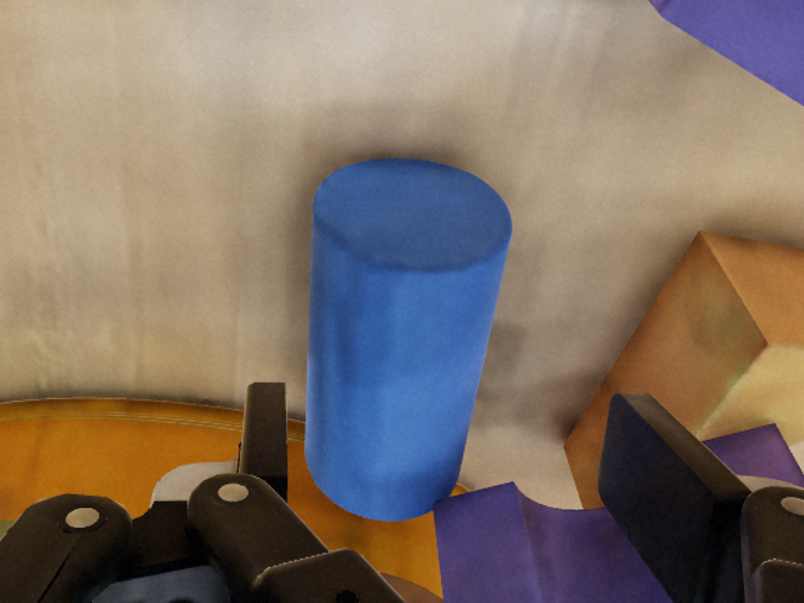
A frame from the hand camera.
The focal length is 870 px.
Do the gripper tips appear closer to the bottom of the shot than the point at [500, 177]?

Yes.

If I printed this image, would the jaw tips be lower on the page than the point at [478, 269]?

Yes.

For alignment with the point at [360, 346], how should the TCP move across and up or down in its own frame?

In the tool frame, pointing the fingers straight at the point at [360, 346] calls for a shift of 1.5cm to the left and 1.1cm up.

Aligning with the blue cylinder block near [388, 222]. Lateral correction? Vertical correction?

1.0cm to the left and 3.5cm up to line up with the blue cylinder block near [388, 222].

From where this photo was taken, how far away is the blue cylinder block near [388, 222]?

Looks like 16.7cm.

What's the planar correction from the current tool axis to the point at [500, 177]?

In the gripper frame, pointing the fingers straight at the point at [500, 177] calls for a shift of 1.7cm to the right and 3.9cm up.

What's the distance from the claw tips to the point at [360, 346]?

Around 2.1cm to the point at [360, 346].

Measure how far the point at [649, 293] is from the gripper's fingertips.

About 7.7cm straight-line.

